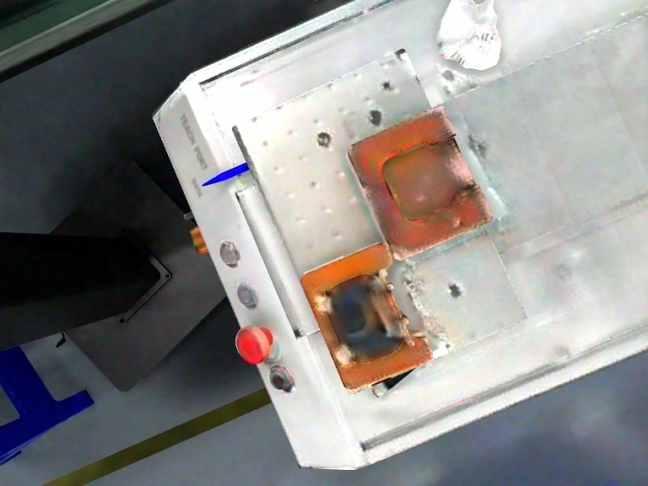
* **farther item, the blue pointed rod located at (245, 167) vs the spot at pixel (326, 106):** the blue pointed rod located at (245, 167)
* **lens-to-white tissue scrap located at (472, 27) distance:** 26.6 cm
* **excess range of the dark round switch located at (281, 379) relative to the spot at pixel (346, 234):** 5.3 cm
